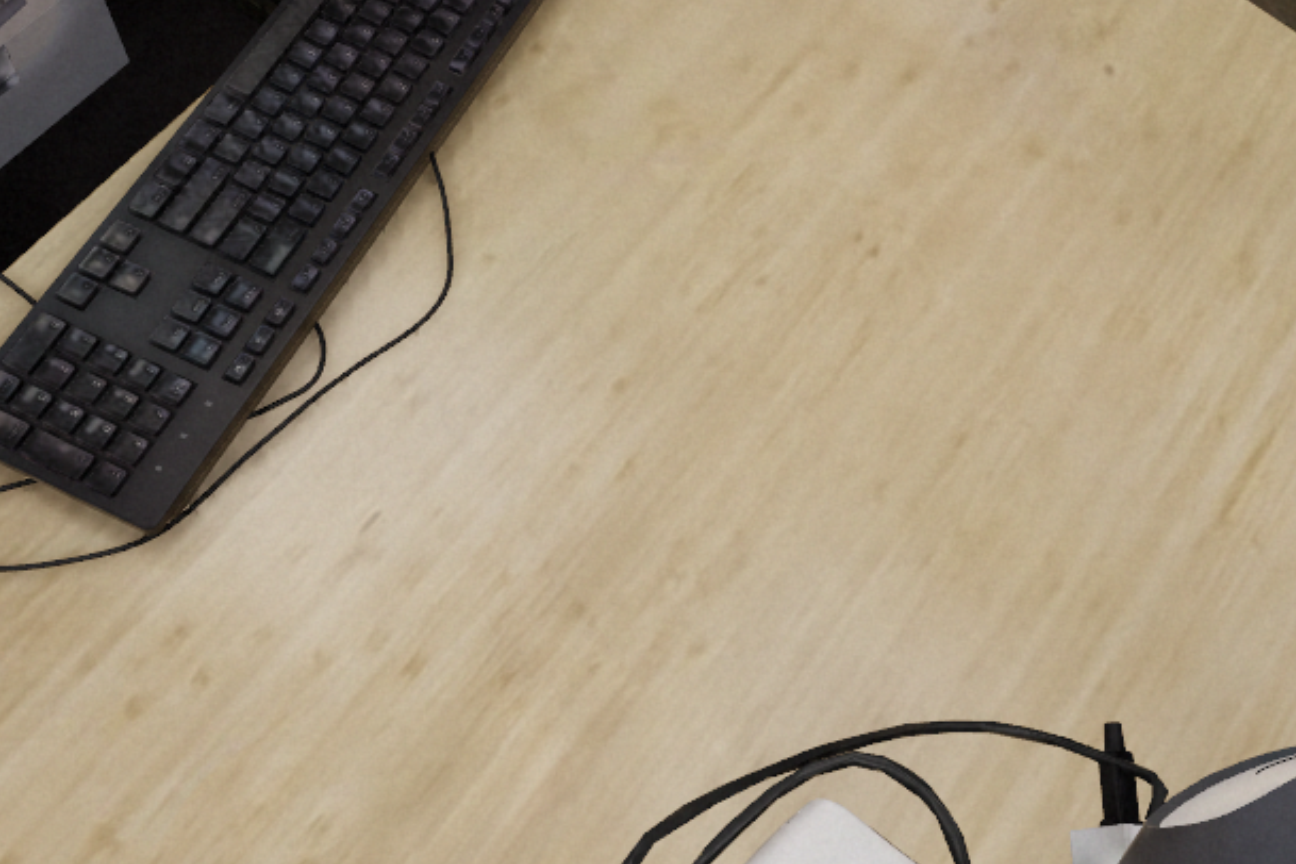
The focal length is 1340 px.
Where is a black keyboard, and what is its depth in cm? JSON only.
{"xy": [364, 43], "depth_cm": 77.5}
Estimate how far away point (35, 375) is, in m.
0.681
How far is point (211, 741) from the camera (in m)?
0.658
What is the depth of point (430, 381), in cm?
73.9
